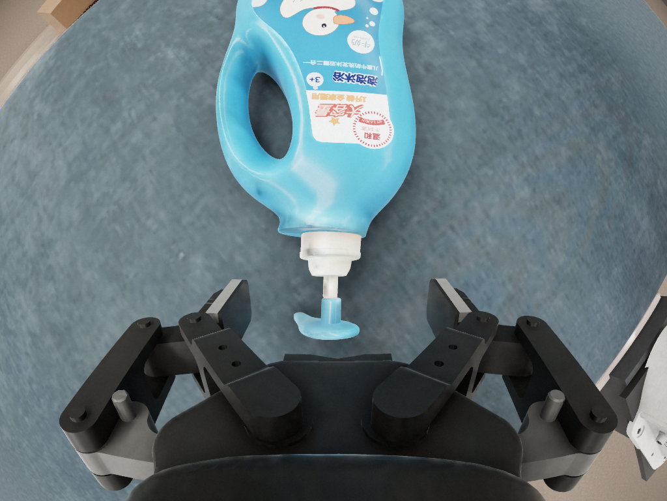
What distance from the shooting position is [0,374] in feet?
0.758

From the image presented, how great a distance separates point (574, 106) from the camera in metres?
0.246

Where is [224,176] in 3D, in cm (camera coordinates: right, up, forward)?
(-8.7, 5.9, 24.2)

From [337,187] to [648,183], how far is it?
37.1cm

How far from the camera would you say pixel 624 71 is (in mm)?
250

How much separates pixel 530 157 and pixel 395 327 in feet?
0.625

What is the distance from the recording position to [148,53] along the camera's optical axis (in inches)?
9.91

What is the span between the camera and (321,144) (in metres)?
0.169

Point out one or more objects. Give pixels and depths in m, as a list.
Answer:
- blue detergent bottle [360, 171]: 0.172 m

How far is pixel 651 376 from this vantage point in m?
0.211

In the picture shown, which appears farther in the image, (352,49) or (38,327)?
(38,327)

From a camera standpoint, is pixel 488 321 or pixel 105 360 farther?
pixel 488 321

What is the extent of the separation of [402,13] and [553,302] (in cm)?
26.8

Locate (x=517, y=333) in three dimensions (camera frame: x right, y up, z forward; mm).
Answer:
(63, -29, 96)

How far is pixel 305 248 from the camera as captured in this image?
185 millimetres

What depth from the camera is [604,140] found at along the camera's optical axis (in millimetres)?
243

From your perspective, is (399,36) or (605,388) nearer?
(399,36)

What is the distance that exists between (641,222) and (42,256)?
2.109 feet
